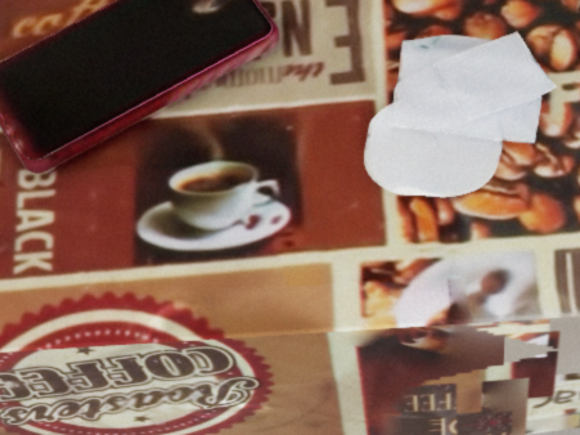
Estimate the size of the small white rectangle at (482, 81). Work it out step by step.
True size ≈ 5.1 cm
Endpoints: (452, 93), (536, 60)
Apparent size = √((536 - 452)² + (93 - 60)²) = 90 px
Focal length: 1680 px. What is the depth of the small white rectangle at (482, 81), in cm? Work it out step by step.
Depth = focal length · true size / apparent size = 1680 · 5.1 / 90 = 95.2 cm
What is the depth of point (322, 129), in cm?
91.5
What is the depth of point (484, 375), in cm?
89.7
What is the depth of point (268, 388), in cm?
91.2
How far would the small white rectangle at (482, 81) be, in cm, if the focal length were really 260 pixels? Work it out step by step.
Depth = focal length · true size / apparent size = 260 · 5.1 / 90 = 14.7 cm
